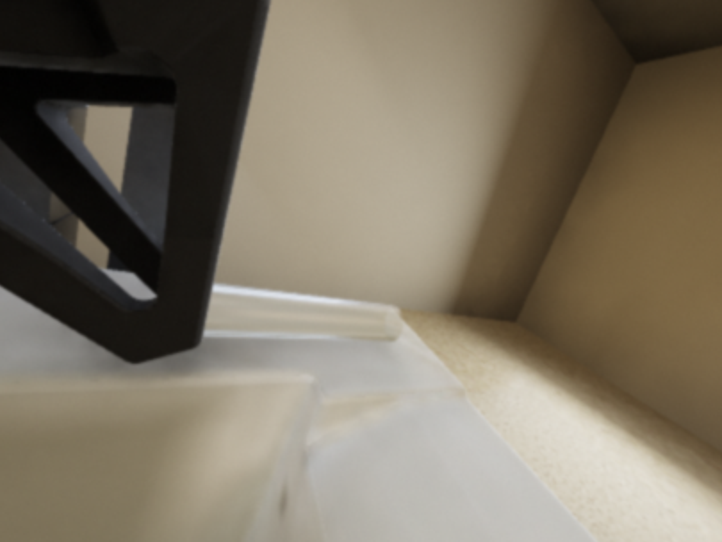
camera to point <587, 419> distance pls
The depth is 139.9 cm.
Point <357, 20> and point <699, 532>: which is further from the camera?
It would be point <357, 20>.
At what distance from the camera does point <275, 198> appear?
I'd estimate 158.0 cm.
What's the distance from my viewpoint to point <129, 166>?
I'd estimate 32.5 cm.
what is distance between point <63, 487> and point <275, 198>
160.9 cm or so.
